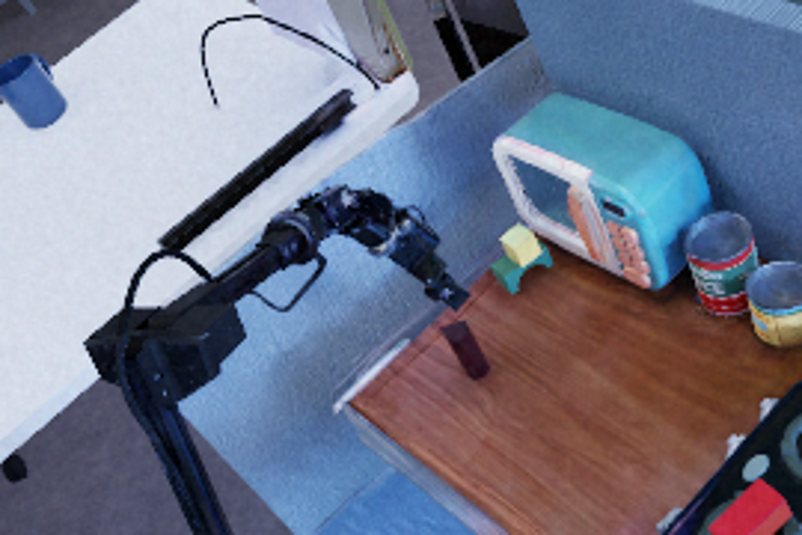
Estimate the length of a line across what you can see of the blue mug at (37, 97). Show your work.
Physical span ~ 12.7 cm
Edge pixels: (6, 59), (57, 121)
Span in the image = sqrt((57 - 6)**2 + (121 - 59)**2) = 80 px
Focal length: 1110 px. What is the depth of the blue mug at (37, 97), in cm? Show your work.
Distance = focal length * physical span / span in the image = 1110 * 12.7 / 80 = 176.2 cm
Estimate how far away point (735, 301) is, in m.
1.108
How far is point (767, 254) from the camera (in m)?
1.158
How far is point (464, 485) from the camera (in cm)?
109.9
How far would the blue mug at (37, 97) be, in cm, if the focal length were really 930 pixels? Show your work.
Distance = focal length * physical span / span in the image = 930 * 12.7 / 80 = 147.6 cm
